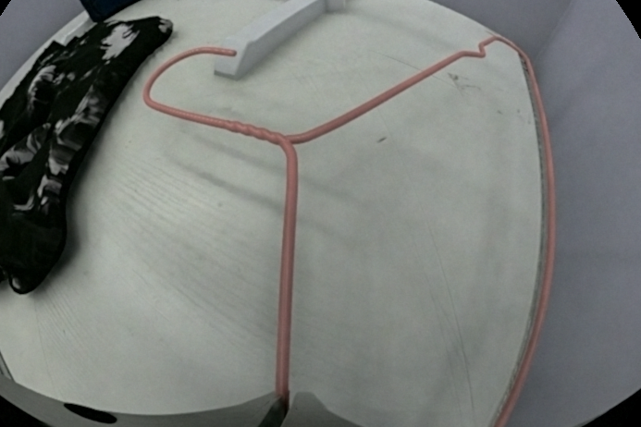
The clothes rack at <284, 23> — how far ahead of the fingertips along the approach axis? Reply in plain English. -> The remaining forward travel before the fingers are even with the clothes rack at <284, 23> is 15.7 cm.
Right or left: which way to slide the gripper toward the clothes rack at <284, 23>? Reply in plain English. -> With the gripper as reference, the clothes rack at <284, 23> sits to the left.
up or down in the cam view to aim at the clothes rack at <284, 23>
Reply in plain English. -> To be aimed dead at the clothes rack at <284, 23>, I should move in my camera view up.
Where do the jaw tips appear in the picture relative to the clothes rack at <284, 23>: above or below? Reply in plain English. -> The jaw tips appear below the clothes rack at <284, 23> in the picture.
